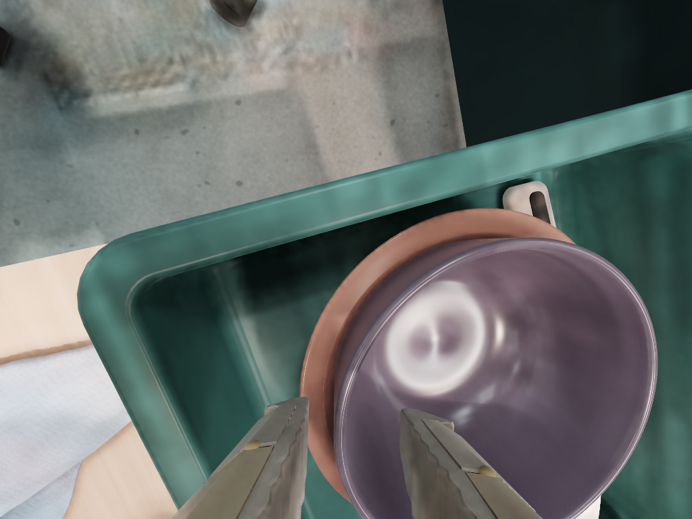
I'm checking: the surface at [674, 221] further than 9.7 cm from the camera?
yes
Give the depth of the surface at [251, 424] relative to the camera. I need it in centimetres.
16.9 cm
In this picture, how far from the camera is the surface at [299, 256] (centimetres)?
17.6 cm
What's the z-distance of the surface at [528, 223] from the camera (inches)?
5.5 in
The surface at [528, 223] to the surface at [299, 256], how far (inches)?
4.6 in
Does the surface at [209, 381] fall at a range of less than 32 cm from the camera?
yes
